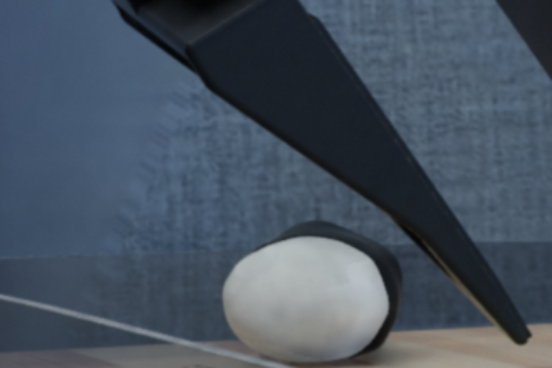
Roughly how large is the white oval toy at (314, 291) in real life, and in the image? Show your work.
Actual span ~ 4.9 cm
Edge pixels: (223, 291), (401, 291)
Span in the image = 401 - 223 = 178 px
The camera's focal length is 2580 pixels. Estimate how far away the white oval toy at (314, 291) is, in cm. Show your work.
Depth = focal length * actual span / span in the image = 2580 * 4.9 / 178 = 71.0 cm
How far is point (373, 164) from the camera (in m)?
0.443
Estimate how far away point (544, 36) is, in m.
0.474
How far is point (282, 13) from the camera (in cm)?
43.2
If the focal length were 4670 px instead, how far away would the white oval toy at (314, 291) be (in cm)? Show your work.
Depth = focal length * actual span / span in the image = 4670 * 4.9 / 178 = 128.6 cm
